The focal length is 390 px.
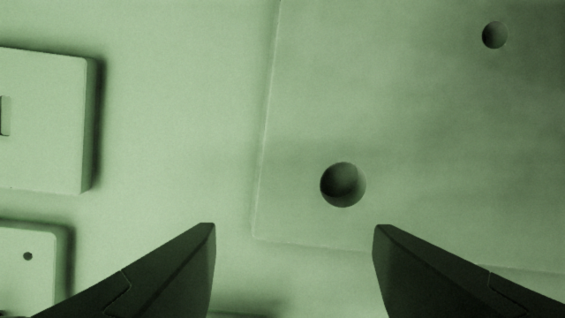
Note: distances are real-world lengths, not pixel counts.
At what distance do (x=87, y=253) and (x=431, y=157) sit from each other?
5.43 inches

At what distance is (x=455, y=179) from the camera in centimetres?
14.3

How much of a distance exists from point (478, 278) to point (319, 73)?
0.279 ft

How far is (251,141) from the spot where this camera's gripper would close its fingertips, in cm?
5.5

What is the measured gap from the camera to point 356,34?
5.24 inches

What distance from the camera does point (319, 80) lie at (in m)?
0.135

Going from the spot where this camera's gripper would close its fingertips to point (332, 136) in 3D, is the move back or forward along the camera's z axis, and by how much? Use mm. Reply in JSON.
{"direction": "forward", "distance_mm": 31}

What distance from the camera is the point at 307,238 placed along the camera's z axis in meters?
0.145

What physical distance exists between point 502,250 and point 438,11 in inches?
3.58

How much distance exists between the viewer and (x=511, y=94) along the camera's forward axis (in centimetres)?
13.8

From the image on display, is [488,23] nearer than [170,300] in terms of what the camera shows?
No

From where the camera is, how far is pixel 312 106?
0.137 meters

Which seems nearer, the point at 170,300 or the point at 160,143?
the point at 170,300

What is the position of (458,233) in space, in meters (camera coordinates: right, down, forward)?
(0.066, 0.028, 0.146)

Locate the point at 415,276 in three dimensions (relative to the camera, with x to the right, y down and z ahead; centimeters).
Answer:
(2.8, 2.4, 8.1)

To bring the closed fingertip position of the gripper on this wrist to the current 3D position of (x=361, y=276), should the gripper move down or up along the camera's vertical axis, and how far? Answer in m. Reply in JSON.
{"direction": "down", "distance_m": 0.026}

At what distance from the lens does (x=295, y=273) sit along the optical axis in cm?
16.1

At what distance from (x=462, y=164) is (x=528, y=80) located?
0.120 ft

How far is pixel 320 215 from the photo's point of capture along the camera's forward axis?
14.3 cm

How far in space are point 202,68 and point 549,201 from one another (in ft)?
0.453

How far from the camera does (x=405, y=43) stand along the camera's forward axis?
0.134m

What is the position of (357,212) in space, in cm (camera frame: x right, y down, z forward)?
(2.8, 2.0, 14.4)

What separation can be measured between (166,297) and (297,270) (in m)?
0.101

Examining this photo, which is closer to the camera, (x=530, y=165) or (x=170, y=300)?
(x=170, y=300)

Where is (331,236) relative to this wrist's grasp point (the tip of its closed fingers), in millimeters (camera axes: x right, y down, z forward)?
(15, 6, 37)
